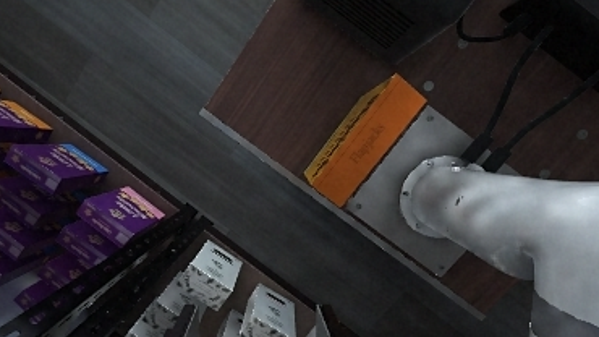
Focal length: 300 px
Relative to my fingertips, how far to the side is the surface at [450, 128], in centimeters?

29.5 centimeters to the right

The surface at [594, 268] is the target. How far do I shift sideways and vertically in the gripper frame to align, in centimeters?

21.0 centimeters to the right and 2.6 centimeters up

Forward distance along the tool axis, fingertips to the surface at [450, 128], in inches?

12.2 inches

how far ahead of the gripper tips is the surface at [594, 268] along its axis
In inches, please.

0.7 inches

